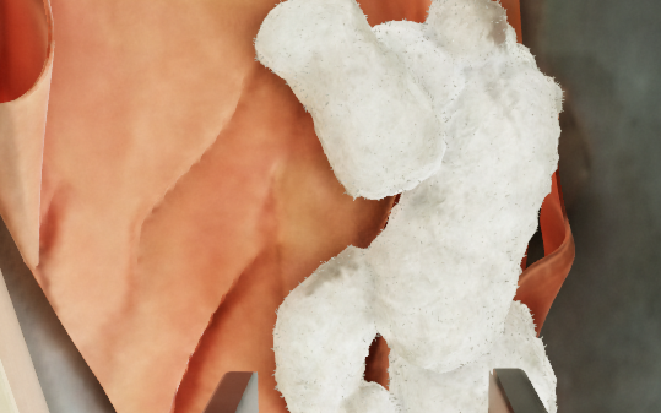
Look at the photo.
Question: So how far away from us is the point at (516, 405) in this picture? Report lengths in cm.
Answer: 16 cm

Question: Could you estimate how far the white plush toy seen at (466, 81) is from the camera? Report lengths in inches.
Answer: 14 in

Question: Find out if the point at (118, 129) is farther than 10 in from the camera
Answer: yes

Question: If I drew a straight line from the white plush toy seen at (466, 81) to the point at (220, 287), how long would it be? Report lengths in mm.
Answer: 123 mm

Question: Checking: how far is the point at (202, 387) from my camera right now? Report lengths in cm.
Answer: 39 cm

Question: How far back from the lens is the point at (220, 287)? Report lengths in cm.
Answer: 38 cm

